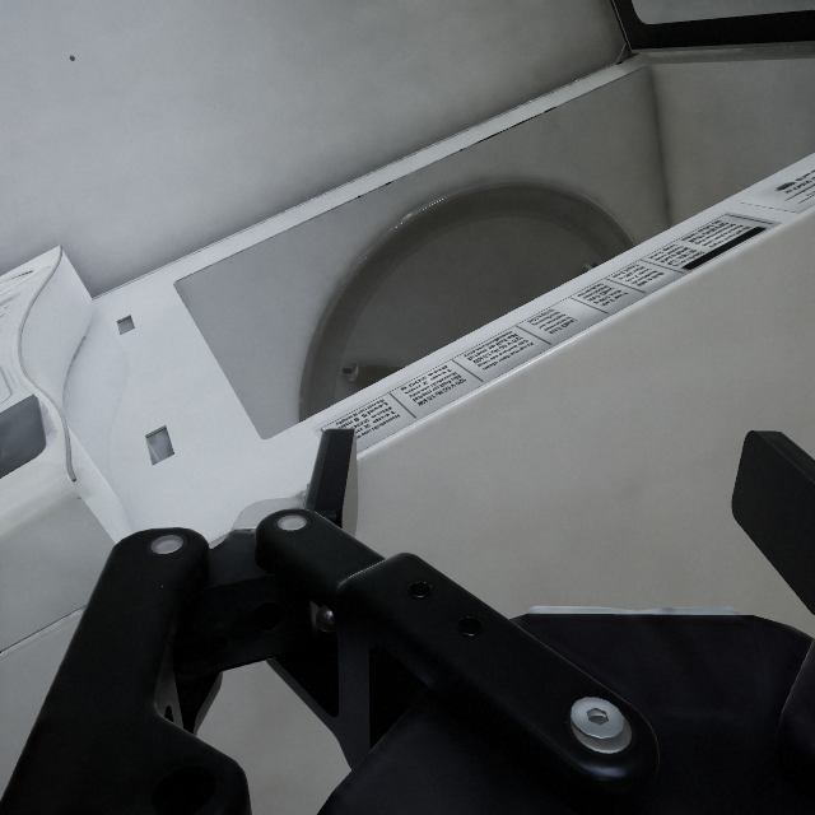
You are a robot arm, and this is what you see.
- Compute the distance from the fingertips to the point at (777, 252). No need to be exact. Say it as you would aloud.
- thirteen centimetres
- Compute the distance from the fingertips to the point at (653, 391). No need to be exact. Say it as you would aloud.
- nine centimetres
- Compute the distance from the fingertips to the point at (278, 475). No need to be exact. Say it as you would aloud.
- eight centimetres
